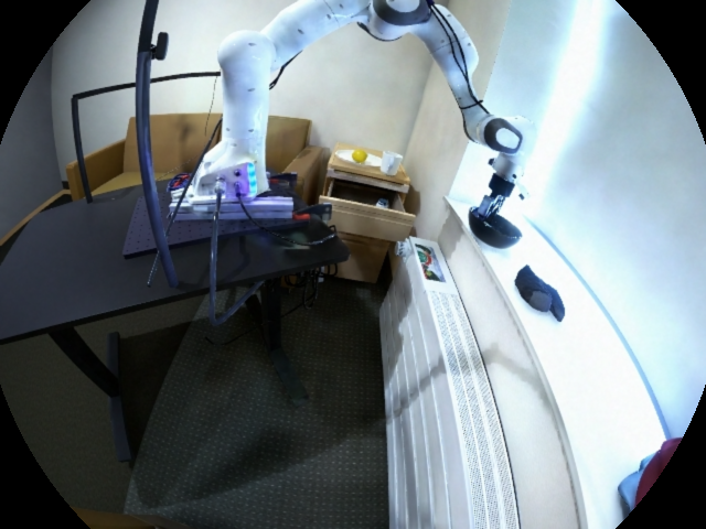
The white plate seen at [377, 162] and the dark bowl seen at [507, 238] are 86.0 cm apart.
The distance from the camera to the white plate seen at [377, 162] is 127.2 cm.
The depth of the dark bowl seen at [507, 238] minus the depth of the dark cloth seen at [537, 300] comes out to 13.8 cm.
Seen from the camera, the point at [527, 425] lies at a depth of 35.2 cm.
The point at [368, 271] has a depth from the camera of 146.4 cm.
